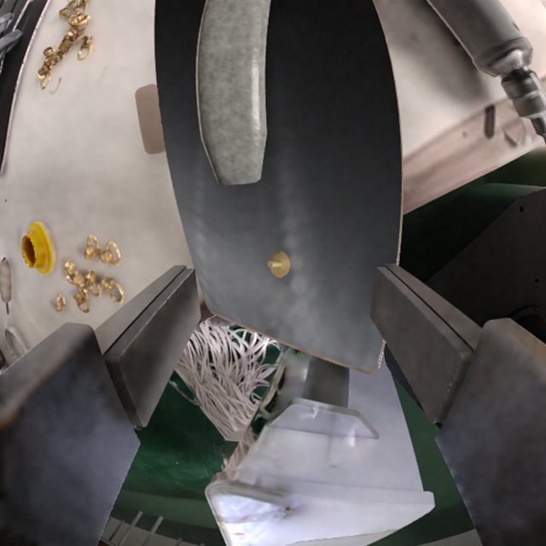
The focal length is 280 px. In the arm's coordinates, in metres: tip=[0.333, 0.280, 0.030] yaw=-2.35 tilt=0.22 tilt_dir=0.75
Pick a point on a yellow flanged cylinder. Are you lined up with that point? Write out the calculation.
Yellow flanged cylinder: pixel (38, 256)
Where the gripper would land: (303, 260)
Offset right in the picture ≈ -0.248 m
Offset up in the picture ≈ -0.012 m
Picture right, in the arm's axes = (cos(yaw), sin(yaw)) = (cos(-2.35), sin(-2.35)) = (-0.703, -0.711)
Picture up, in the arm's axes = (-sin(yaw), cos(yaw)) = (0.711, -0.703)
Move = offset right × picture right + offset up × picture up = -0.248 × (-0.703, -0.711) + (-0.012) × (0.711, -0.703) = (0.166, 0.185) m
Goal = tip + move = (0.333, 0.280) + (0.166, 0.185) = (0.499, 0.465) m
Length of the move = √(0.166² + 0.185²) = 0.249 m
Lined up (within 0.02 m)? 0.249 ≥ 0.02, so no
